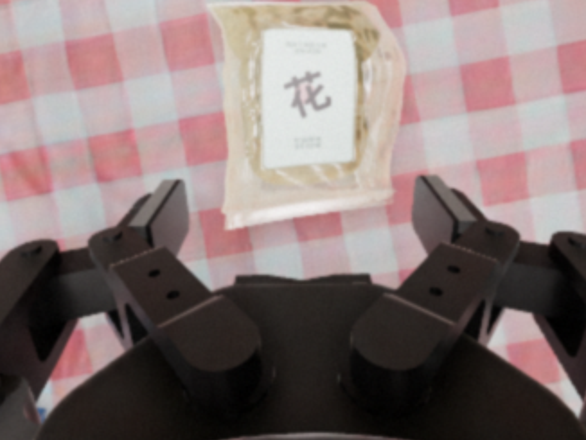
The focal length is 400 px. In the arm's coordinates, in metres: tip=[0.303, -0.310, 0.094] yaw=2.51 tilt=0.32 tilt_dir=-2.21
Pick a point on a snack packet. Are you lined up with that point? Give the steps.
Snack packet: pixel (326, 115)
Spot straight below the gripper: (298, 182)
Error right in the picture ≈ 0.015 m
Error up in the picture ≈ 0.034 m
Picture right, in the arm's axes = (cos(yaw), sin(yaw)) = (cos(2.51), sin(2.51)) = (-0.807, 0.590)
Picture up, in the arm's axes = (-sin(yaw), cos(yaw)) = (-0.590, -0.807)
Move = error right · picture right + error up · picture up = 0.015 · (-0.807, 0.590) + 0.034 · (-0.590, -0.807) = (-0.032, -0.019) m
Goal = tip + move = (0.303, -0.310) + (-0.032, -0.019) = (0.271, -0.329) m
Length of the move = √((-0.032)² + (-0.019)²) = 0.037 m
Lined up (within 0.02 m)? 0.037 ≥ 0.02, so no
